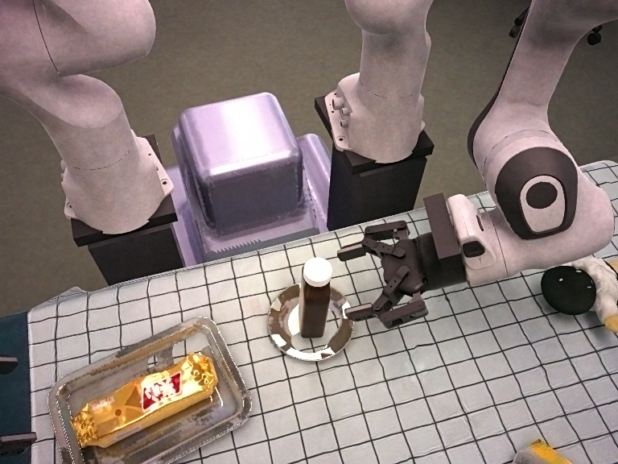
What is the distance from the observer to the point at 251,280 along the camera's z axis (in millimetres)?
856

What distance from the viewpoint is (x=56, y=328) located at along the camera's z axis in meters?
0.81

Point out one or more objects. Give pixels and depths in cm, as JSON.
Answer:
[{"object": "gold snack package", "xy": [107, 420], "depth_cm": 67.7}, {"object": "plate", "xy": [286, 316], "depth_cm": 82.1}, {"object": "dark brown bottle", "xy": [317, 296], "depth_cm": 70.1}]

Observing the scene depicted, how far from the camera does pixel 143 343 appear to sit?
77.4 centimetres

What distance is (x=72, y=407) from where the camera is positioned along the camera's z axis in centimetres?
73.4

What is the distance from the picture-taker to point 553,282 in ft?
2.61

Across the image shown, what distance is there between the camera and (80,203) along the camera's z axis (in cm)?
85.8

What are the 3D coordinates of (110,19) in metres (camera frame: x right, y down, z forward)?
(-0.234, -0.250, 0.624)

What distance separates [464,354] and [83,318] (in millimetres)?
582

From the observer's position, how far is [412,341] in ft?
2.64

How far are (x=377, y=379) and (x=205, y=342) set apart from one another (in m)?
0.26

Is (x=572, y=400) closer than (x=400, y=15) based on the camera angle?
No

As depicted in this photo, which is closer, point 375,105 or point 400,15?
point 400,15

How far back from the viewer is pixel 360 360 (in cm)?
78.4

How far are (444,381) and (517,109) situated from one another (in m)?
0.39

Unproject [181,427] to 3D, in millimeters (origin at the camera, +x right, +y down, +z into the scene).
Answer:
(-173, 265, 721)

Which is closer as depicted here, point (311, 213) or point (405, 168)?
point (405, 168)

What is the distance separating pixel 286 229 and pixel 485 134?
55.5cm
